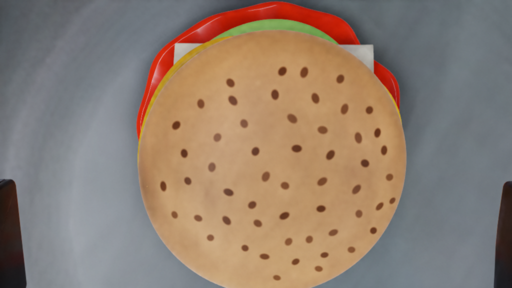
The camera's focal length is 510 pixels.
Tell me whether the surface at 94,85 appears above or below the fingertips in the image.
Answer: Above
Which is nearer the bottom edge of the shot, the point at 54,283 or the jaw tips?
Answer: The point at 54,283
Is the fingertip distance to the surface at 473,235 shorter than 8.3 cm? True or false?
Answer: False
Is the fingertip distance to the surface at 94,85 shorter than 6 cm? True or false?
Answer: False
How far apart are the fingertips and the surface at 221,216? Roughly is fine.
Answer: 1 cm
